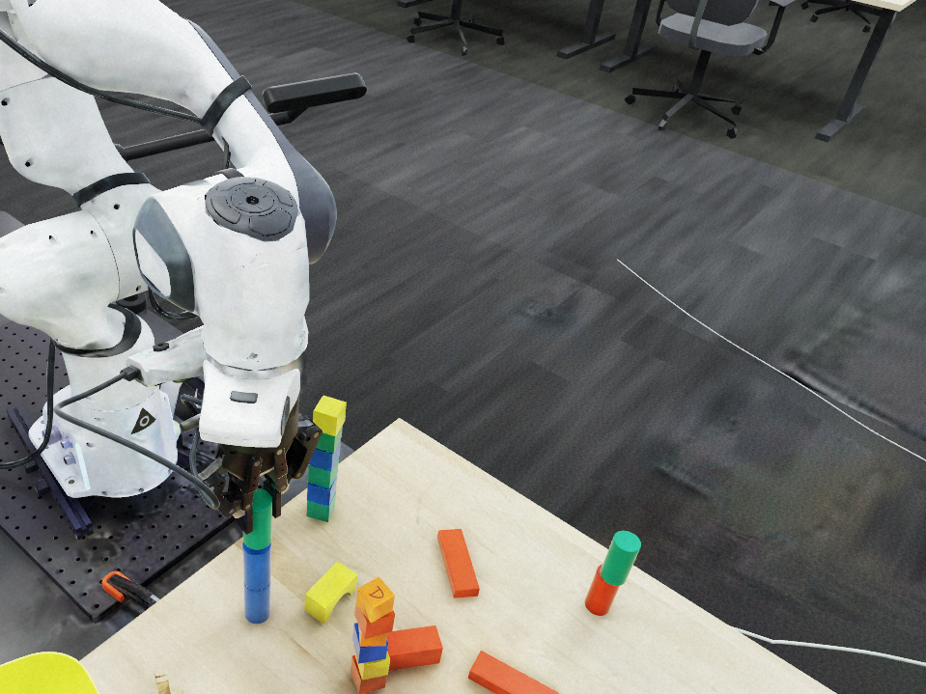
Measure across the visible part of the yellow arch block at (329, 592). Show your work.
Real span ≈ 6.6 cm
Edge pixels: (310, 614), (350, 570)
Span in the image = sqrt((350 - 310)^2 + (614 - 570)^2) = 59 px
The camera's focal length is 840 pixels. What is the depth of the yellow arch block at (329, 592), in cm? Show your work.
Depth = focal length * real span / span in the image = 840 * 6.6 / 59 = 94.0 cm
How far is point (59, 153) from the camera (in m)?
0.901
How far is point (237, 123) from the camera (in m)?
0.753
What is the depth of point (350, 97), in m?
1.381
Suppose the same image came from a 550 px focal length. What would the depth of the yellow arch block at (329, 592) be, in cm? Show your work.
Depth = focal length * real span / span in the image = 550 * 6.6 / 59 = 61.5 cm
